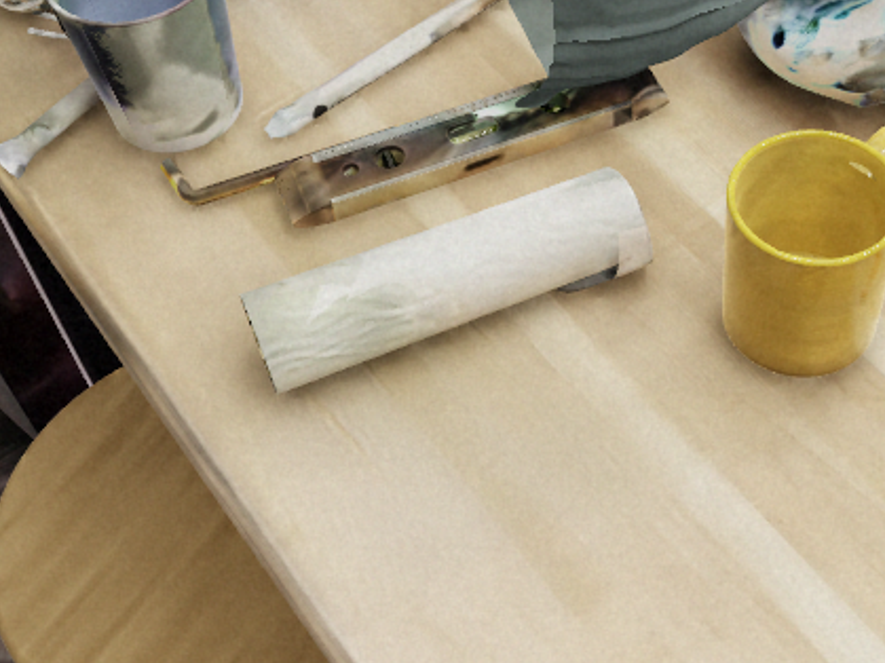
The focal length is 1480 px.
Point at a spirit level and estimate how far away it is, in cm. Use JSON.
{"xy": [499, 127], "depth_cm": 87.4}
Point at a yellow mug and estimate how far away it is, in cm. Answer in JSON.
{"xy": [843, 231], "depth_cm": 78.8}
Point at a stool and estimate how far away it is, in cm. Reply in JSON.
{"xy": [98, 516], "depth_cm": 110.7}
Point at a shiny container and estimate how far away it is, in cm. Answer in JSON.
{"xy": [174, 91], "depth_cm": 84.8}
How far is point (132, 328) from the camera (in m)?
0.82
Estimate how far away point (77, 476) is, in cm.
112.9
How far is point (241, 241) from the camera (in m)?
0.85
